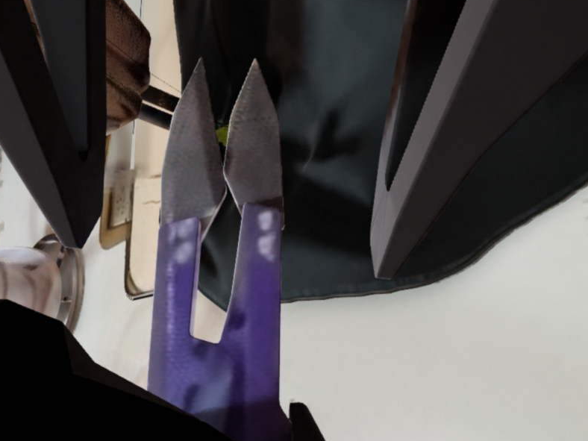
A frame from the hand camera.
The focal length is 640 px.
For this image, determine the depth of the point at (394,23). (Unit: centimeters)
Close to 22.3 centimeters.

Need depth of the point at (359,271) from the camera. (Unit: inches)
Approximately 8.7 inches.

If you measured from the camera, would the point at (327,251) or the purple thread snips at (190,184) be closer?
The purple thread snips at (190,184) is in front.

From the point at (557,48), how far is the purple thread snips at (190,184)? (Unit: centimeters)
approx 8.1 centimeters

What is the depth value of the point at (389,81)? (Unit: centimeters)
I'd say 22.8 centimeters.

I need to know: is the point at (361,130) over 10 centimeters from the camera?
Yes

